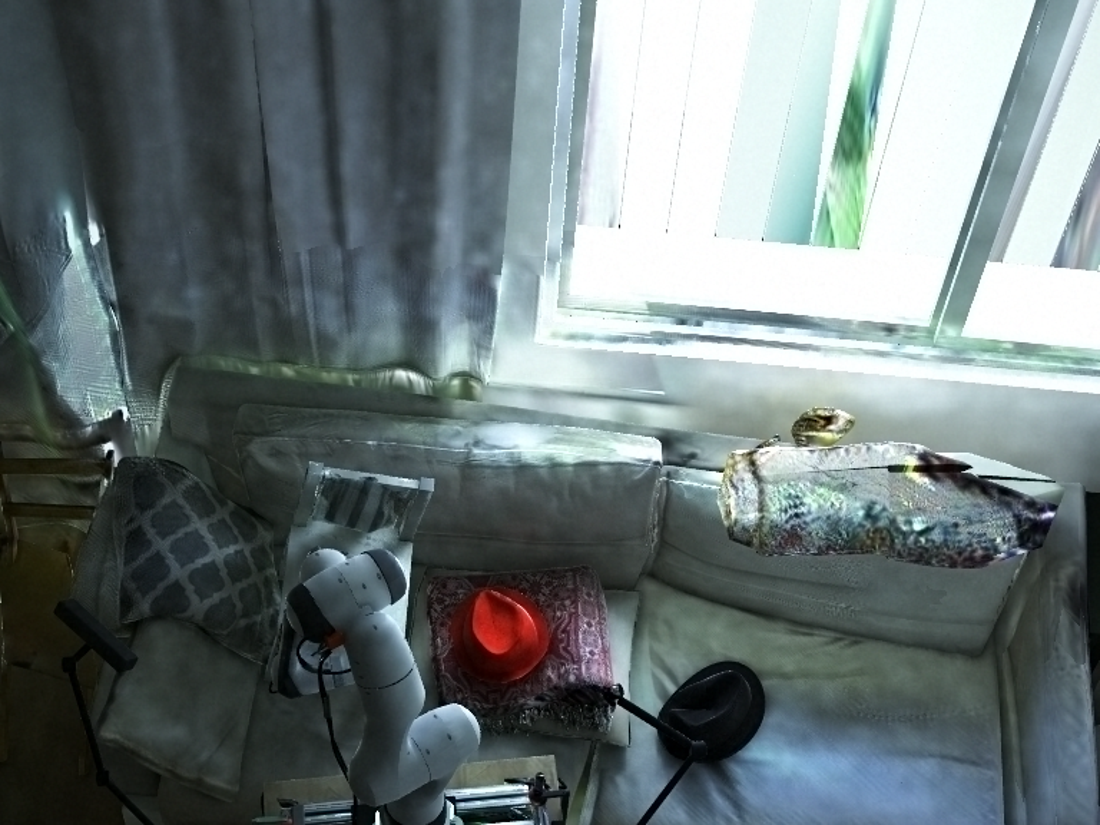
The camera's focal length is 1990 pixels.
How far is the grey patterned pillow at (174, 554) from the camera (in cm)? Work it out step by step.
True span ≈ 43.0 cm
Endpoints: (84, 537), (276, 573)
Span in the image = √((276 - 84)² + (573 - 537)²) = 195 px
Depth = focal length · true span / span in the image = 1990 · 43.0 / 195 = 438.8 cm
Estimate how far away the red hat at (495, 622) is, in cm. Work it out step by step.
True span ≈ 20.8 cm
Endpoints: (486, 588), (511, 680)
Span in the image = √((511 - 486)² + (680 - 588)²) = 95 px
Depth = focal length · true span / span in the image = 1990 · 20.8 / 95 = 435.7 cm
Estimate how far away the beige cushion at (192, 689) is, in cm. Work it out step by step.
True span ≈ 31.8 cm
Endpoints: (161, 774), (211, 638)
Span in the image = √((211 - 161)² + (774 - 638)²) = 145 px
Depth = focal length · true span / span in the image = 1990 · 31.8 / 145 = 436.4 cm
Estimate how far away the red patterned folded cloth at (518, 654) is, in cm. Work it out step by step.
True span ≈ 39.5 cm
Endpoints: (431, 661), (609, 648)
Span in the image = √((609 - 431)² + (661 - 648)²) = 178 px
Depth = focal length · true span / span in the image = 1990 · 39.5 / 178 = 441.6 cm
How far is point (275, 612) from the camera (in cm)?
442.5
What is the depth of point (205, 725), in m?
4.243
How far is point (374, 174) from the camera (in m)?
4.019
